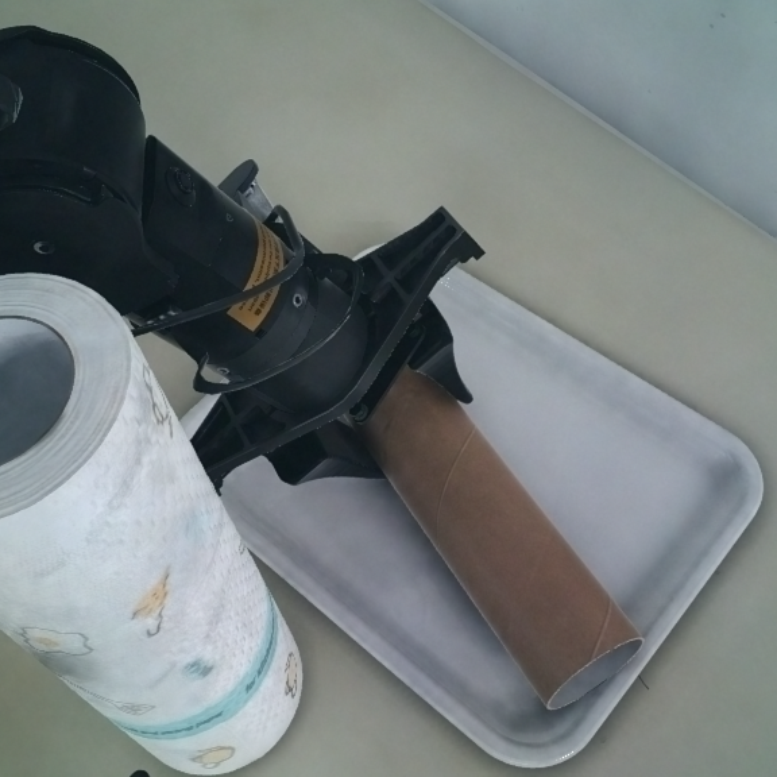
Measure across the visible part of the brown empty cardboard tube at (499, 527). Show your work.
Real span ≈ 4.8 cm
Endpoints: (449, 566), (534, 500)
Apparent span = √((534 - 449)² + (566 - 500)²) = 108 px
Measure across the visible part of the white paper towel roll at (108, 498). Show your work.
Real span ≈ 8.0 cm
Endpoints: (2, 629), (176, 417)
Apparent span = √((176 - 2)² + (629 - 417)²) = 274 px
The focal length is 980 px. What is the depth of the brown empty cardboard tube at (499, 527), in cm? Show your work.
Distance from the camera = focal length × real span / apparent span = 980 × 4.8 / 108 = 43.6 cm
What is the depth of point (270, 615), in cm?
39.5
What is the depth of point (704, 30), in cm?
51.6
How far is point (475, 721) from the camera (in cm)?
42.5
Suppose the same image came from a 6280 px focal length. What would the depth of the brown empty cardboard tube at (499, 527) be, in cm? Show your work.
Distance from the camera = focal length × real span / apparent span = 6280 × 4.8 / 108 = 279.1 cm
